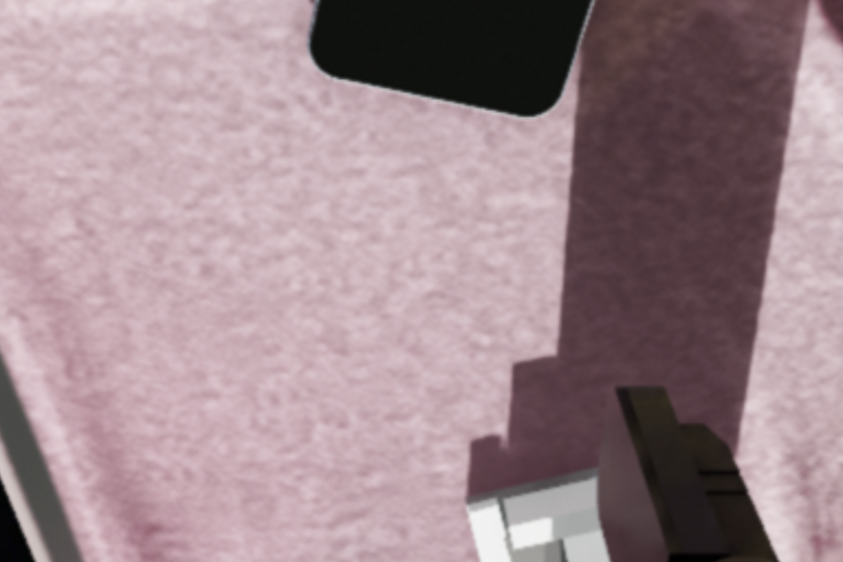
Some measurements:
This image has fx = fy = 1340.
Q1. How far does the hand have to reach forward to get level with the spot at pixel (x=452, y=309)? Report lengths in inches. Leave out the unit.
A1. 7.8

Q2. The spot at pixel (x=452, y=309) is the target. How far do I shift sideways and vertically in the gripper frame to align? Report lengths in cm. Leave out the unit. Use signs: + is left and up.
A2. (-4.0, -9.5)

